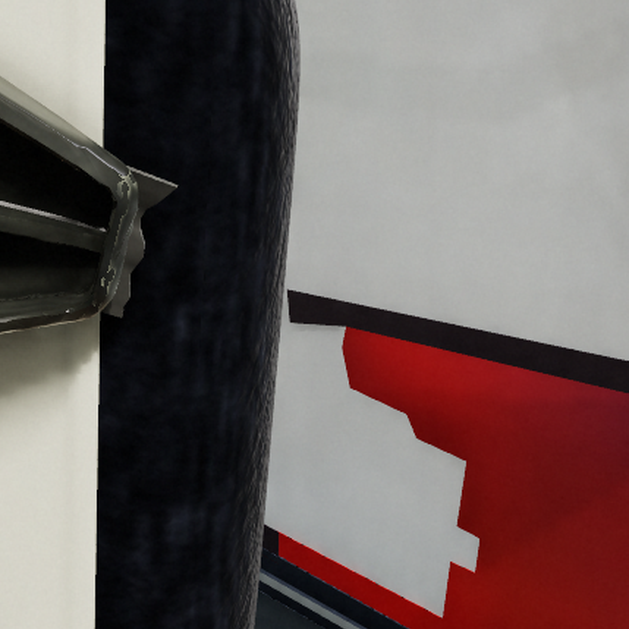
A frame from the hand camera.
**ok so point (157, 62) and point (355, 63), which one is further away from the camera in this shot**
Point (355, 63) sits farther back.

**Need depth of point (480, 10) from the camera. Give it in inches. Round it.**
9 inches.

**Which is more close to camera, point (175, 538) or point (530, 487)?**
Point (175, 538) is closest.

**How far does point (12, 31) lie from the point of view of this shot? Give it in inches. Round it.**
I'd say 4 inches.

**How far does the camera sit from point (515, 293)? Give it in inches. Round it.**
The depth is 10 inches.

